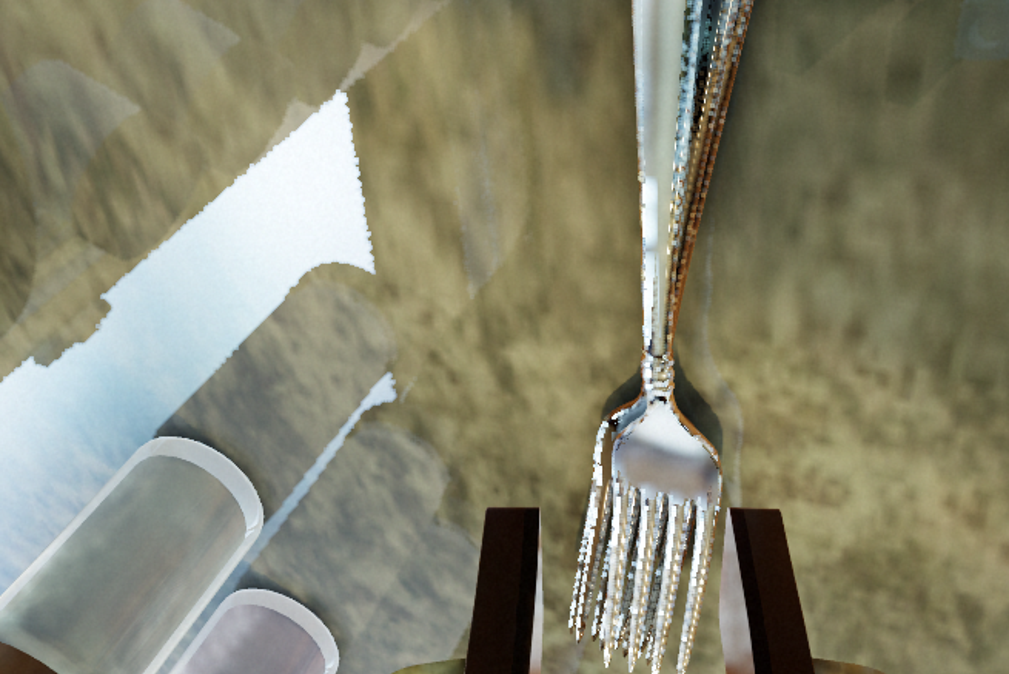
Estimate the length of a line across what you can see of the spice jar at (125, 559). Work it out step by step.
Actual size ≈ 4.1 cm
Endpoints: (75, 516), (195, 620)
Size in pixels = √((195 − 75)² + (620 − 516)²) = 159 px
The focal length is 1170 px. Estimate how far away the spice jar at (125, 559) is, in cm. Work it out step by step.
Depth = focal length × actual size ÷ size in pixels = 1170 × 4.1 ÷ 159 = 30.2 cm
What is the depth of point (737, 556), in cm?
14.6
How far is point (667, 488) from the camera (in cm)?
26.3
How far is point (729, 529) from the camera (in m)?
0.154
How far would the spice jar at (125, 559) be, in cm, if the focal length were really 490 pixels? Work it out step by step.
Depth = focal length × actual size ÷ size in pixels = 490 × 4.1 ÷ 159 = 12.6 cm
